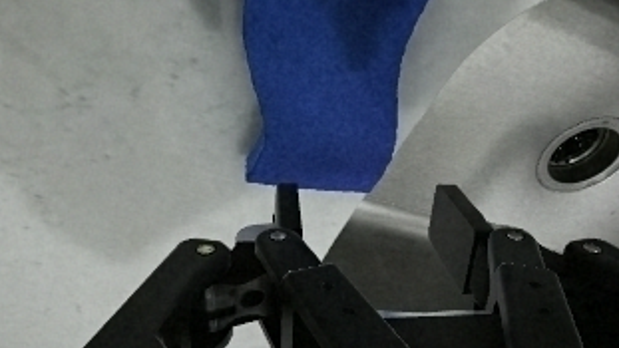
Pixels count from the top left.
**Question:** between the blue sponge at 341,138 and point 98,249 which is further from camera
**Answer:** point 98,249

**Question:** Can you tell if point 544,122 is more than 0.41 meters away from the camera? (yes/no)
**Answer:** yes

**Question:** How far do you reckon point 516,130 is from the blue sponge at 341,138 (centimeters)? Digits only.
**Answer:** 41.8

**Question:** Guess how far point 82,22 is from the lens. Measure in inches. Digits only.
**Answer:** 8.6

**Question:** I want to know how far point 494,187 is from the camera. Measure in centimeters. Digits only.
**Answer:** 63.6

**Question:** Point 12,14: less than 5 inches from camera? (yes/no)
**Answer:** no

